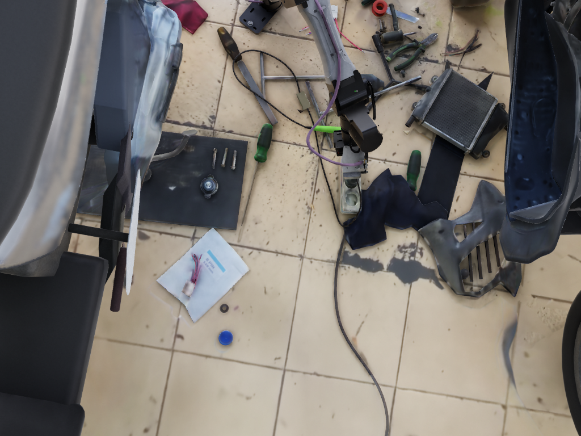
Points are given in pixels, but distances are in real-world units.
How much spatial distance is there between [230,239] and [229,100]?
1.242 ft

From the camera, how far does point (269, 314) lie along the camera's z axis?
5.170 ft

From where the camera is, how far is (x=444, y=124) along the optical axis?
5.270 ft

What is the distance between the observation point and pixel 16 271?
1136 mm

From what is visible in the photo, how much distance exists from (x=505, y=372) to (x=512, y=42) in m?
0.841

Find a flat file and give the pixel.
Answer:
[233,47]

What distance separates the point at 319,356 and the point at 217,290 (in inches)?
12.58

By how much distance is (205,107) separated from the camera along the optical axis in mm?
1623

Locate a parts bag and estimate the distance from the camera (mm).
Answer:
[211, 280], 1572 mm

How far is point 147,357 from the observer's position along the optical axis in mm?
1553

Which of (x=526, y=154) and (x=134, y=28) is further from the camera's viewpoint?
(x=526, y=154)

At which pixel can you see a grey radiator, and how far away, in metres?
(447, 117), 1.609 metres

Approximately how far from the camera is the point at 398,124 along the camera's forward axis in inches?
64.53

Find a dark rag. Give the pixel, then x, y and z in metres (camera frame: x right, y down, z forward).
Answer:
[378, 207], at (0.230, -0.028, 1.571)

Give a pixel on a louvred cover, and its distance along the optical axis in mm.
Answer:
(444, 255), 1583 mm

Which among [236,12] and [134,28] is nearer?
[134,28]

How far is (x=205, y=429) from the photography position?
1.541 meters

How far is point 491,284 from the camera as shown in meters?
1.575

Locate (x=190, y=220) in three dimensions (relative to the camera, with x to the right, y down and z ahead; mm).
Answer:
(-265, 7, 1584)

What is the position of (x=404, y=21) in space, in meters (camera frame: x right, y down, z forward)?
(0.317, -0.548, 1.668)

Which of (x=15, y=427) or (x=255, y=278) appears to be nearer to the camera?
(x=15, y=427)

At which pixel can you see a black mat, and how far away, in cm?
[185, 176], 159.4 cm

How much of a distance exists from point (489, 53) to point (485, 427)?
101.4 centimetres
